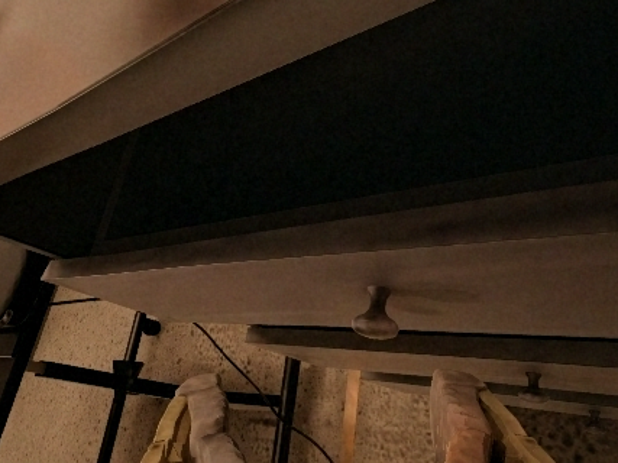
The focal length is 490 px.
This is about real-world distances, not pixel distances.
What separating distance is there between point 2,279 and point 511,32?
0.733 metres

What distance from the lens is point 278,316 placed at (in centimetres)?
38.1

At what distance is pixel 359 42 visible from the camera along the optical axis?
445mm

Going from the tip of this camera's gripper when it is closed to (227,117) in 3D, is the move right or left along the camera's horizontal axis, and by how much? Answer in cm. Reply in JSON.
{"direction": "left", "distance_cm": 9.3}

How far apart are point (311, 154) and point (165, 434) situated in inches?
12.81

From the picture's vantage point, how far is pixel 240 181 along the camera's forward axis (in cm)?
48.0

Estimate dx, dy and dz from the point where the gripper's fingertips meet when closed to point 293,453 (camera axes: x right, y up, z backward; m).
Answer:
(-0.042, -0.436, -0.925)

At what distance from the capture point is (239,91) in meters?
0.545

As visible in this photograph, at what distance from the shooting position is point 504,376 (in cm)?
47.8

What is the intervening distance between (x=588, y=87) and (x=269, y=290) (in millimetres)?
223

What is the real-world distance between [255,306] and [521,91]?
23.0 centimetres

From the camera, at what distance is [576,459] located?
77.5cm

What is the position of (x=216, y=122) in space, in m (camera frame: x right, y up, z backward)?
(-0.097, 0.114, -0.514)

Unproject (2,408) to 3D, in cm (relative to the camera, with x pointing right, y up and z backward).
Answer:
(-42.1, -24.3, -66.5)

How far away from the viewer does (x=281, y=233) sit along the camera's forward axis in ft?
0.815

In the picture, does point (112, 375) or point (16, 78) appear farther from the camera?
point (112, 375)

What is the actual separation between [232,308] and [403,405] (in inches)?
27.67

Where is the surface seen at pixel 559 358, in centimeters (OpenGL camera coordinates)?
(18.5, -9.3, -37.1)

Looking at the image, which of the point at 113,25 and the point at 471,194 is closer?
the point at 113,25

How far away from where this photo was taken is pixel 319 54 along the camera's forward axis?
47.7 centimetres

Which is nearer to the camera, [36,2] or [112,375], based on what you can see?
[36,2]

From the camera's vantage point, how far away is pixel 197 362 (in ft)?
4.629

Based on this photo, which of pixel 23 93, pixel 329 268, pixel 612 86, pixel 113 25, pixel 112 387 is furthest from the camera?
pixel 112 387

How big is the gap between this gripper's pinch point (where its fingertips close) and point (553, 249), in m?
0.093

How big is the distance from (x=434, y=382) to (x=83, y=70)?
144 mm

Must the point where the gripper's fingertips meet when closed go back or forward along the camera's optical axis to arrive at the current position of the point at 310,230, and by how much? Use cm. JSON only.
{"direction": "forward", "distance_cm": 6.4}

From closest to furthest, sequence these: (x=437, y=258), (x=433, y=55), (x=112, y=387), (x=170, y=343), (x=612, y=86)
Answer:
1. (x=437, y=258)
2. (x=612, y=86)
3. (x=433, y=55)
4. (x=112, y=387)
5. (x=170, y=343)
